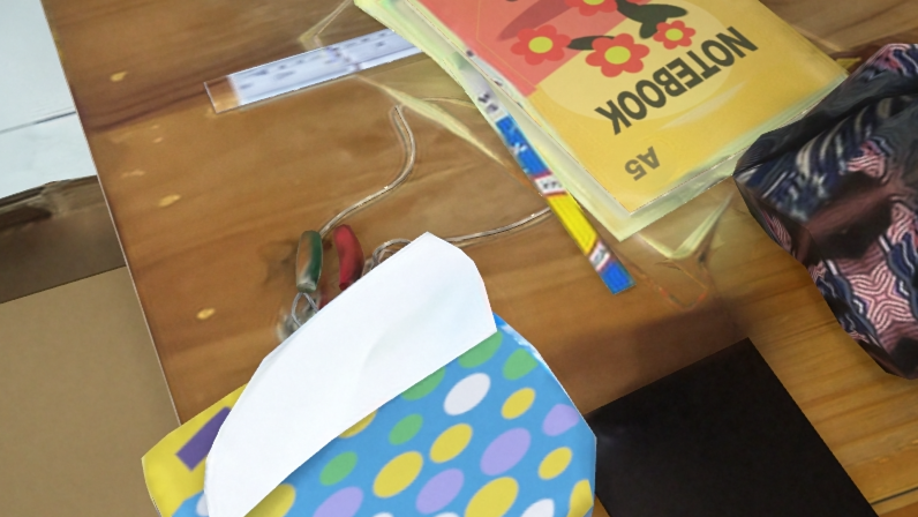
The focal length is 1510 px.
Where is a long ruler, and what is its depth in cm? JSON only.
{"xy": [323, 65], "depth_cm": 86.9}
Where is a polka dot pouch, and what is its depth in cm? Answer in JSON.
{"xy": [373, 457], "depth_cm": 69.3}
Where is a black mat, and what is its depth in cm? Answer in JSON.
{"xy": [701, 473], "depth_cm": 71.2}
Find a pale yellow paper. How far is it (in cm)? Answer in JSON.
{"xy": [639, 219], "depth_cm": 79.9}
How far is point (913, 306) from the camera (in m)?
0.715
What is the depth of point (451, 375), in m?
0.715
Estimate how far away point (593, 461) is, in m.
0.695
